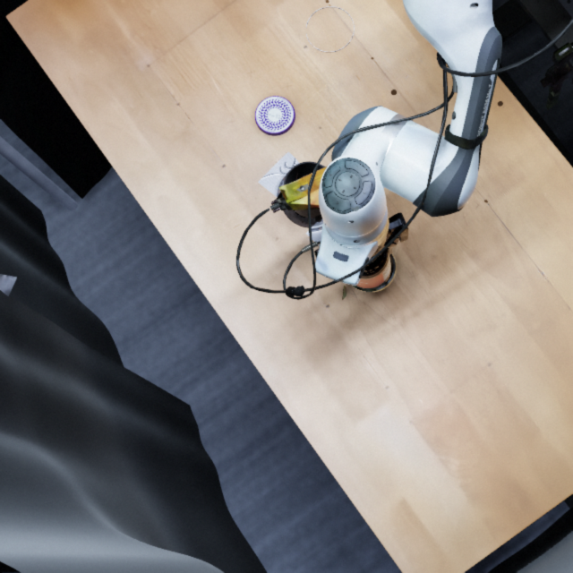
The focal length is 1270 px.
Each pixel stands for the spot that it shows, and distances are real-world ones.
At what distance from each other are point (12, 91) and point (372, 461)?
98.1 cm

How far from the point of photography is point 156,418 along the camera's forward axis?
2.411 m

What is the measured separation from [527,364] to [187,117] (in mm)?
686

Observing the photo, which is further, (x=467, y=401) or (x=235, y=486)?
(x=235, y=486)

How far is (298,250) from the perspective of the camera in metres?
2.033

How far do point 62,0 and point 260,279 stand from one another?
606 millimetres

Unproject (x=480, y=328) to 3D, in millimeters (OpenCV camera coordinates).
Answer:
(302, 65, 1974)

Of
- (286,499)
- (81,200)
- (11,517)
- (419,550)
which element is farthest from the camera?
(81,200)

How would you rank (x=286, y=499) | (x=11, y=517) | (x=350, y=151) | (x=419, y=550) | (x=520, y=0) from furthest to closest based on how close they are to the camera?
1. (x=286, y=499)
2. (x=520, y=0)
3. (x=419, y=550)
4. (x=350, y=151)
5. (x=11, y=517)

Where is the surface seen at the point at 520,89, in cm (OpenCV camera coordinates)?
(52.5, -44.1, 283.8)

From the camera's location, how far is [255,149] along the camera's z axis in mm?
2076

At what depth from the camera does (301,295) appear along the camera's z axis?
1.747 m

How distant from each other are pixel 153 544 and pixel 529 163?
0.843 metres

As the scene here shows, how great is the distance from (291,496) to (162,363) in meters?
0.424

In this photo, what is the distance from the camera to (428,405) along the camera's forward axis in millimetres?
1958

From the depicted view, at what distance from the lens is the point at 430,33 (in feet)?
5.042

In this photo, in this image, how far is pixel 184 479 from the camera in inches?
94.73

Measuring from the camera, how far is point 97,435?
5.912ft

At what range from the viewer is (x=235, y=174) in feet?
6.795

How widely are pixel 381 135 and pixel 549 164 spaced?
482 millimetres

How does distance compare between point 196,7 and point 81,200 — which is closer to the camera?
point 196,7

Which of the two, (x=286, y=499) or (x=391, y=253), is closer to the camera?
(x=391, y=253)

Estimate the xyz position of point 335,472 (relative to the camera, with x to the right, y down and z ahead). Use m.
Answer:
(0.075, 0.287, 1.954)
